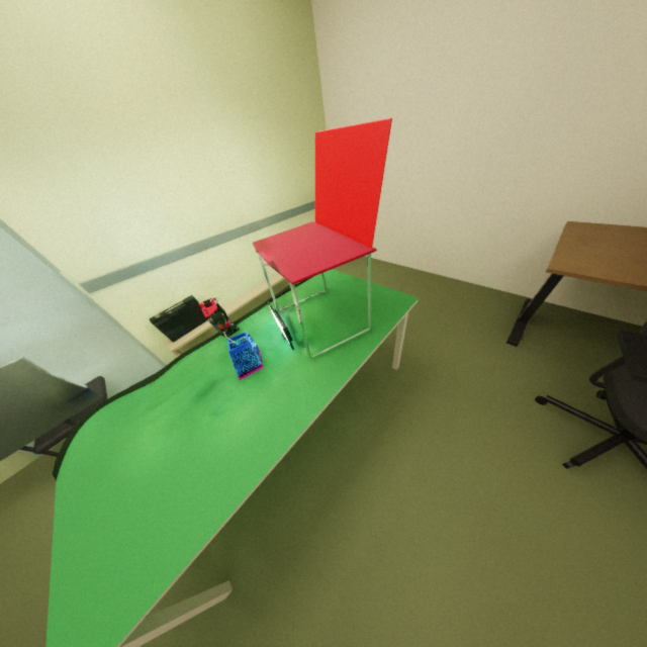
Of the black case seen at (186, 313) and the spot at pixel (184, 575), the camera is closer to the spot at pixel (184, 575).
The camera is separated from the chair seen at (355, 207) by 78.1 cm.
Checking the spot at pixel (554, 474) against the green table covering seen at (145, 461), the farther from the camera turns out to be the spot at pixel (554, 474).
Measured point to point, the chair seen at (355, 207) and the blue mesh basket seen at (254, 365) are 84.3 cm apart.
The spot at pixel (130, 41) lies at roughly 122.1 cm from the camera.
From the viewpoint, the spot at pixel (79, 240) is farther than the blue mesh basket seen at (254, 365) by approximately 39.5 cm.
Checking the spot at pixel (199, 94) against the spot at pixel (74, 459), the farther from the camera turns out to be the spot at pixel (199, 94).
